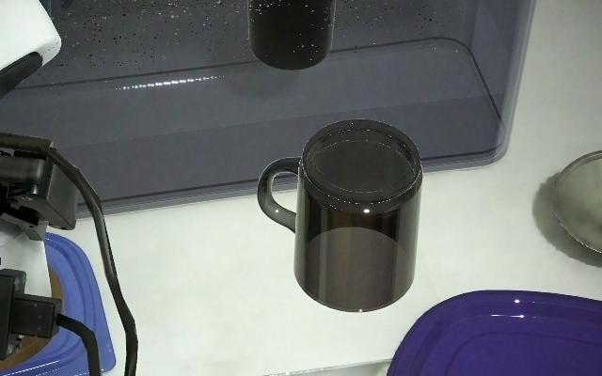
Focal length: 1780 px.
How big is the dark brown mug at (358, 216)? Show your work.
Actual size ≈ 11.1 cm
Edges: (316, 132), (399, 299)
Apparent size = √((399 - 316)² + (299 - 132)²) = 186 px
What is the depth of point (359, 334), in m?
1.01
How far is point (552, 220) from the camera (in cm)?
108.4
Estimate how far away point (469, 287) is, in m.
1.04
